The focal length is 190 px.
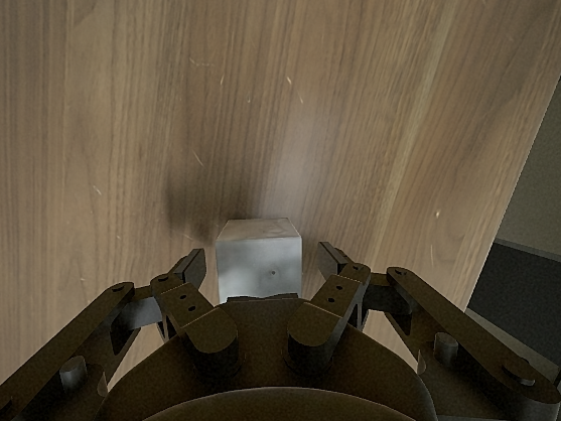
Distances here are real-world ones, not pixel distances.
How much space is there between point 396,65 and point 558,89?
177.4cm

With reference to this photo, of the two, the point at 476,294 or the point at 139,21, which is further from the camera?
the point at 476,294

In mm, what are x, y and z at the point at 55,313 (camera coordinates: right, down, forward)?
(-209, 94, 161)

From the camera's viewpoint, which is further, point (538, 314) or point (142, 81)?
point (538, 314)

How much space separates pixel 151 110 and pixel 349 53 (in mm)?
164

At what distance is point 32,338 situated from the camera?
6.41 inches

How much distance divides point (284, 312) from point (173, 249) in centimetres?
13.3

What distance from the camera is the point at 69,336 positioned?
2.34 inches

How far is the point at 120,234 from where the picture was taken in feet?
0.51

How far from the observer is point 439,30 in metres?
0.16

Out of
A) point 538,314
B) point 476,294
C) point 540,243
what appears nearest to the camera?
point 538,314

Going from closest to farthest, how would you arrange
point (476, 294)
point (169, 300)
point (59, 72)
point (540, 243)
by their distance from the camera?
1. point (169, 300)
2. point (59, 72)
3. point (476, 294)
4. point (540, 243)

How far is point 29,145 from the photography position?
0.13m

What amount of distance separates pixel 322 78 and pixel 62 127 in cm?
21.1

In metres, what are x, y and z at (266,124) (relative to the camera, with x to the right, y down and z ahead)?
(-0.014, -0.072, 0.152)

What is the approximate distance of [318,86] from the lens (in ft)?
0.50

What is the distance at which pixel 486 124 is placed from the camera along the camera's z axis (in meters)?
0.18

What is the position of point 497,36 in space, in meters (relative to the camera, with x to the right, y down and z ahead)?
(0.172, -0.142, 0.163)

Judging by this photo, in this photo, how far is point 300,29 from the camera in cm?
14.2

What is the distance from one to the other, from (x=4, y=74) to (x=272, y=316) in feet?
0.83

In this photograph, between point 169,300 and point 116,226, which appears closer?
point 169,300

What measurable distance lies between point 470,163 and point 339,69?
0.14 m

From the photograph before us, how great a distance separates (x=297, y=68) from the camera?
0.15 metres
